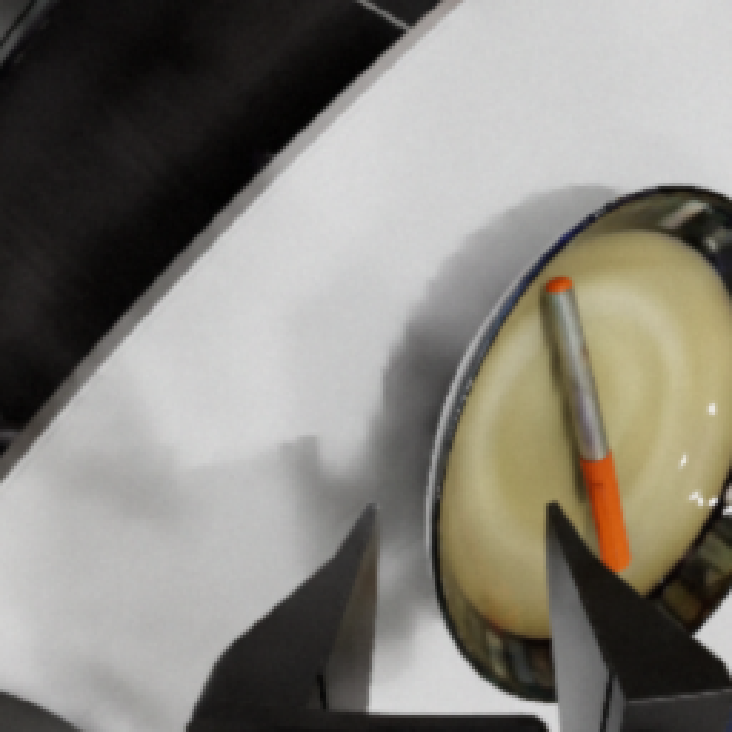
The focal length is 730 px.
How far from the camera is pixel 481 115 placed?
252 millimetres

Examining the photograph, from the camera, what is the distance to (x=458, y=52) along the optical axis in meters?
0.24

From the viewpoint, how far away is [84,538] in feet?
0.73

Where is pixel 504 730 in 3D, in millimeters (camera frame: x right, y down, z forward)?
(21, 61, 110)

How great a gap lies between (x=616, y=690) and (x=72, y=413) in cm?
16.8

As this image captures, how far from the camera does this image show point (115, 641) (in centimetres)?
23.5

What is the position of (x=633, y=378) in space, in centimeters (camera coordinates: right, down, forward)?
(11.2, 0.7, 29.5)

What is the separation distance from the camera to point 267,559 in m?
0.26

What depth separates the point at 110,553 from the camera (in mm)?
228

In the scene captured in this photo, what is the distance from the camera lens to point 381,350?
0.26 meters

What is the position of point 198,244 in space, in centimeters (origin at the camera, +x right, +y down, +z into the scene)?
(-5.5, -3.8, 23.2)

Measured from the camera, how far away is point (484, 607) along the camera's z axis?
0.855 ft

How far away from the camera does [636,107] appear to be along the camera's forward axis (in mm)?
285

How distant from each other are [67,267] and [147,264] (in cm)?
10.5
